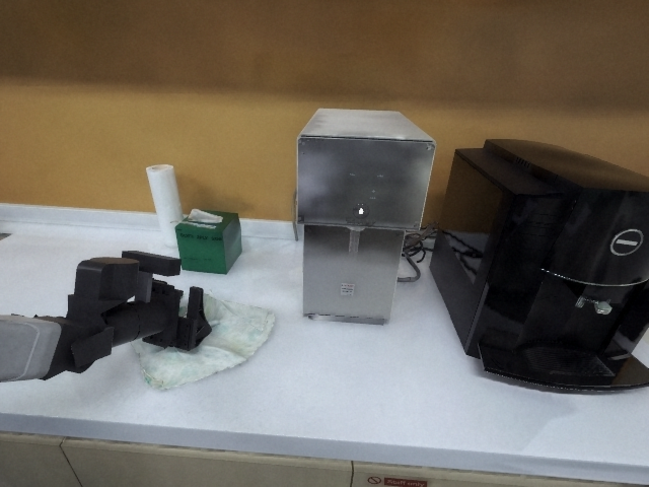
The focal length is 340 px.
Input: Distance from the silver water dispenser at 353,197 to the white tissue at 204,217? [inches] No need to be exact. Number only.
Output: 18
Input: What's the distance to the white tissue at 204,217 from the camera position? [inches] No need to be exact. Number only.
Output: 31
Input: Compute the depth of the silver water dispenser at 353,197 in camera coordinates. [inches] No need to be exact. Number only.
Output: 18
